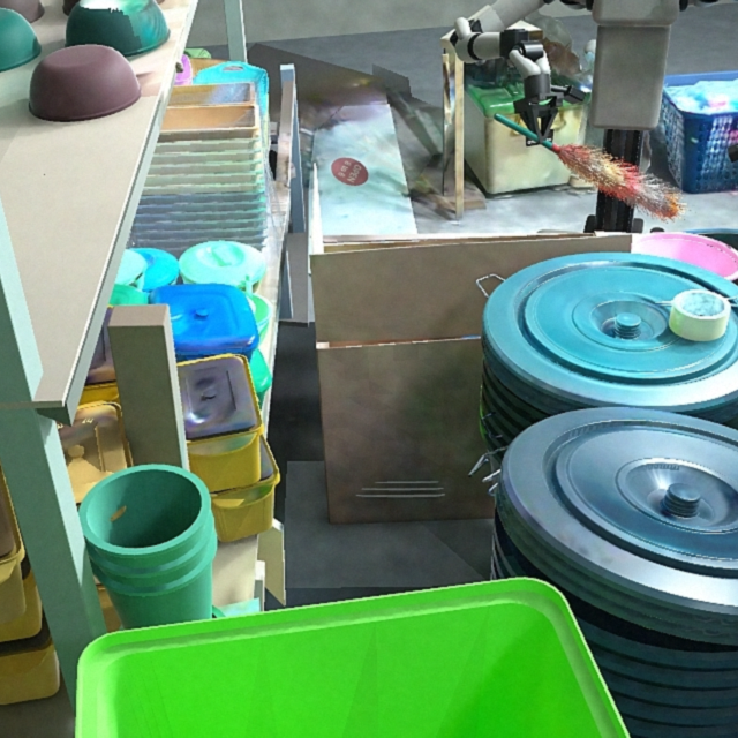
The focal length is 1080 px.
From the viewpoint of this photo, the duster @ (x=662, y=204) is 2.43m away.
To fit around the maroon bowl @ (x=93, y=89), the fingers should spread 0.16m.
